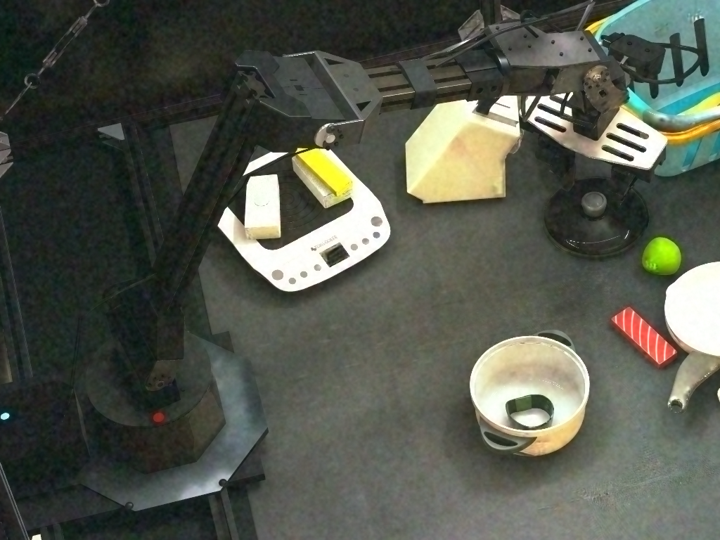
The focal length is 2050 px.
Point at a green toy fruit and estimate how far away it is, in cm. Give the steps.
Position in the image: (669, 262)
Edge pixels: (644, 251), (680, 261)
Size in the image = sqrt((680 - 644)^2 + (261 - 251)^2) = 37 px
Physical size ≈ 3.9 cm
Distance from the camera = focal length * physical size / size in the image = 2050 * 3.9 / 37 = 216.1 cm
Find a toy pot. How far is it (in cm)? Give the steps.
Position in the image: (532, 372)
Edge pixels: (516, 337), (548, 453)
Size in the image = sqrt((548 - 516)^2 + (453 - 337)^2) = 120 px
Physical size ≈ 12.3 cm
Distance from the camera = focal length * physical size / size in the image = 2050 * 12.3 / 120 = 210.1 cm
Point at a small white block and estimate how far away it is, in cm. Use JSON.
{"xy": [306, 178], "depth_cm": 220.8}
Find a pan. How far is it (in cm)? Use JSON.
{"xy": [699, 333], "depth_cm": 209.2}
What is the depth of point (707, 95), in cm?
230.3
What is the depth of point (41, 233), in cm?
225.7
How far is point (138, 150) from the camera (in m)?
2.297
